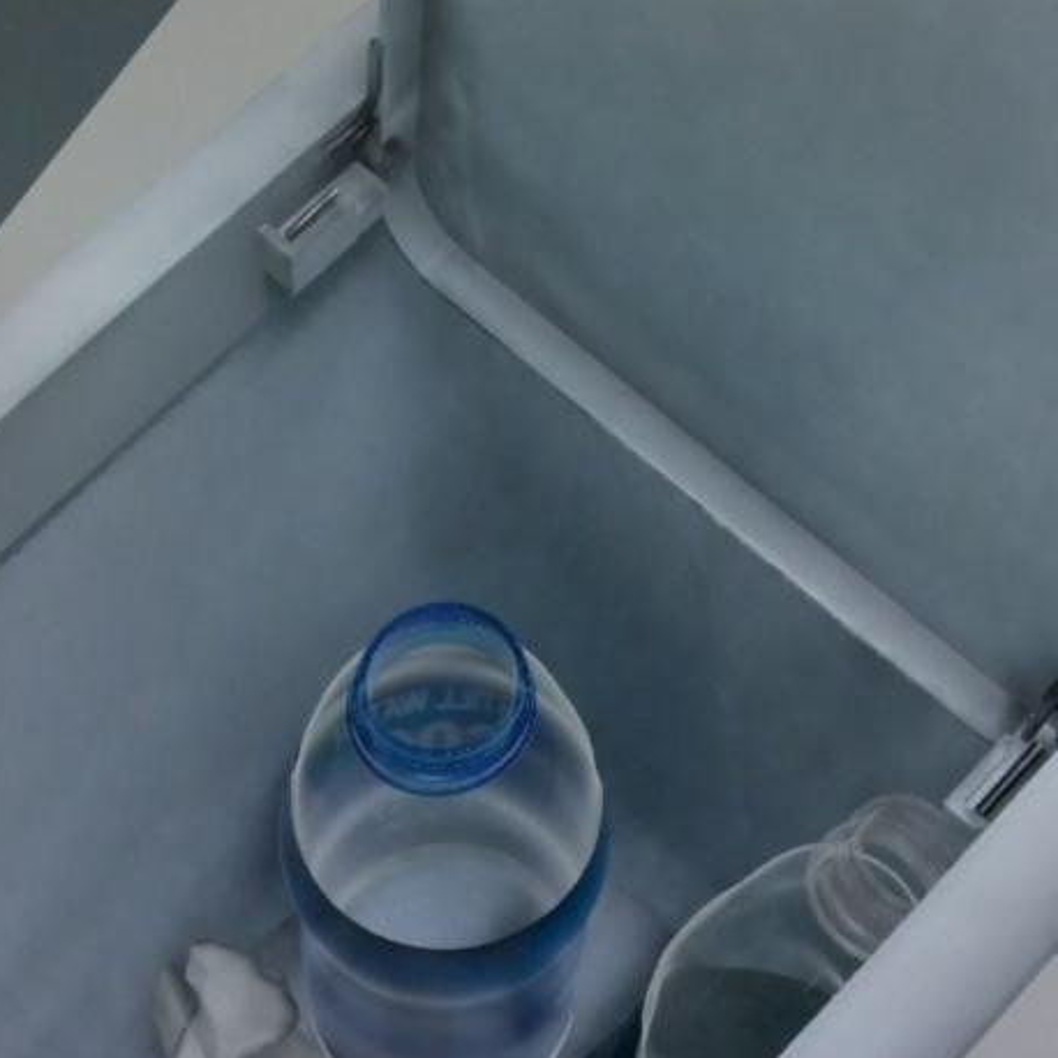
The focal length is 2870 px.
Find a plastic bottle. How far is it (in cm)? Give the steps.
Pixel: (437, 839)
Endpoints: (279, 822), (598, 898)
Span in the image = √((598 − 279)² + (898 − 822)²) = 328 px
Actual span ≈ 7.1 cm
Distance from the camera = focal length × actual span ÷ span in the image = 2870 × 7.1 ÷ 328 = 62.1 cm
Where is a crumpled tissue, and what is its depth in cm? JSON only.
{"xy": [255, 1008], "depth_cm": 70.1}
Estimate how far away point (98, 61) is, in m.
1.790
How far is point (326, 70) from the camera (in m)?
0.478
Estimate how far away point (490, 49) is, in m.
0.454
